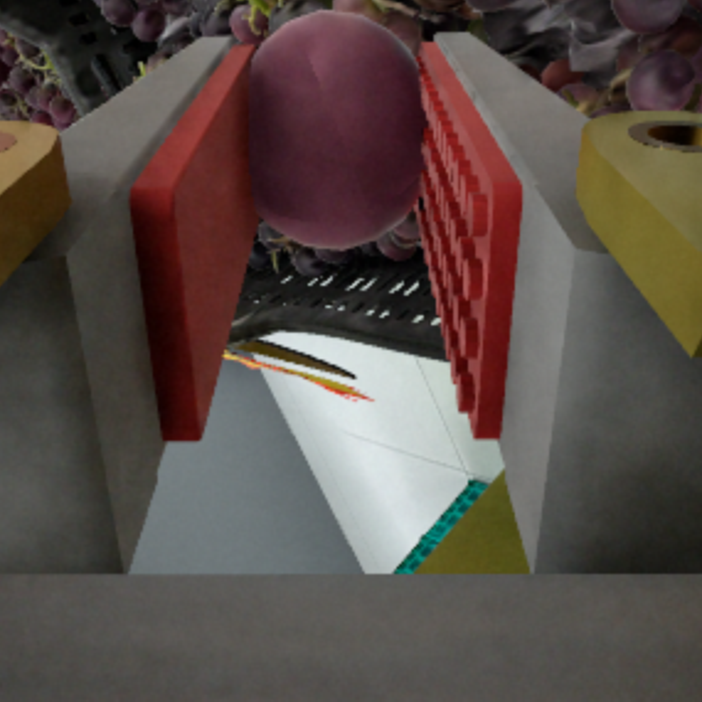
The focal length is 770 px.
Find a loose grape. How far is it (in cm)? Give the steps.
Pixel: (331, 67)
Edges: (338, 12), (338, 248)
Span in the image = 248 - 12 = 236 px
Real span ~ 2.8 cm
Depth = focal length * real span / span in the image = 770 * 2.8 / 236 = 9.1 cm
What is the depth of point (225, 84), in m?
0.081
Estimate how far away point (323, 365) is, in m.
0.600
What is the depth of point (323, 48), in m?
0.088
